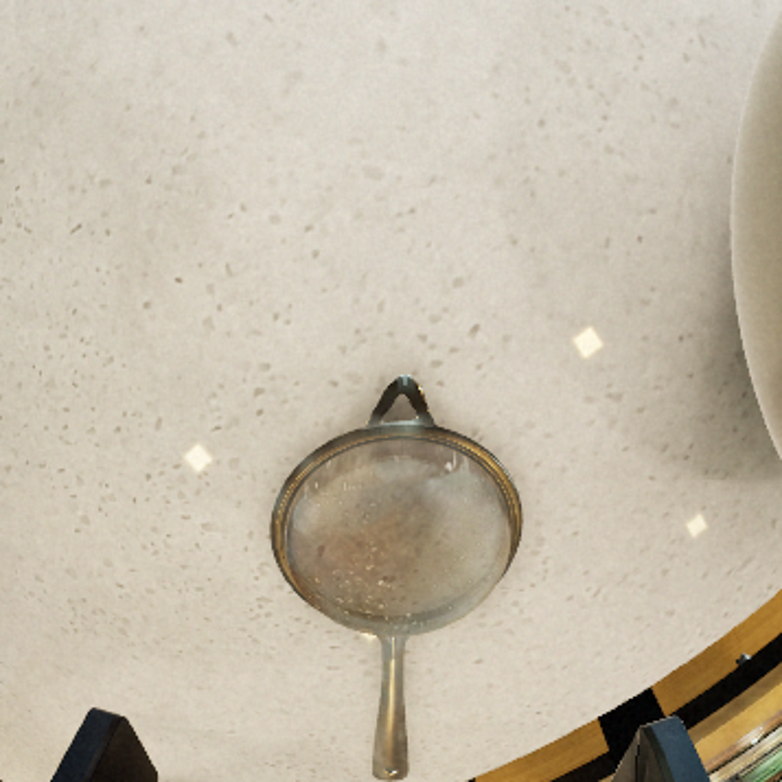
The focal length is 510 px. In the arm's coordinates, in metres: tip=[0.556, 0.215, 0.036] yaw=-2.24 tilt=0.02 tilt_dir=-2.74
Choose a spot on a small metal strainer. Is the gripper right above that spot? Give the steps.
Small metal strainer: at (336, 539)
Going straight down, the gripper lands at: (385, 564)
Offset right in the picture: about -0.013 m
Offset up in the picture: about 0.006 m
Picture right, in the arm's axes = (cos(yaw), sin(yaw)) = (cos(-2.24), sin(-2.24)) = (-0.620, -0.784)
Picture up, in the arm's axes = (-sin(yaw), cos(yaw)) = (0.784, -0.620)
Move = offset right * picture right + offset up * picture up = -0.013 * (-0.620, -0.784) + 0.006 * (0.784, -0.620) = (0.013, 0.006) m
Target = tip + move = (0.556, 0.215) + (0.013, 0.006) = (0.569, 0.221) m
Length of the move = sqrt(0.013^2 + 0.006^2) = 0.014 m
Lined up (within 0.02 m)? 0.014 < 0.02, so yes
